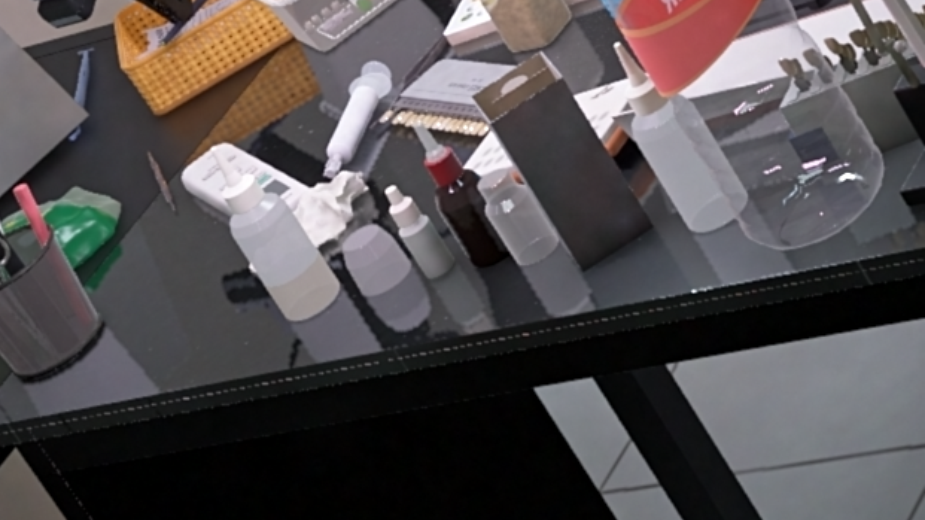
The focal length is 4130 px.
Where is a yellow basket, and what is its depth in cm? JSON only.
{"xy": [163, 82], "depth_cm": 311.9}
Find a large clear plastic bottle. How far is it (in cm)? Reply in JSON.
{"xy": [715, 30], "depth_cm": 232.1}
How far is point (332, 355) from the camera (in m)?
2.61
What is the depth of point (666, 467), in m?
3.54
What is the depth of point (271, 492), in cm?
296.4
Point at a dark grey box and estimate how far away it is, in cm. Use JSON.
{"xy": [562, 176], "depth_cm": 250.0}
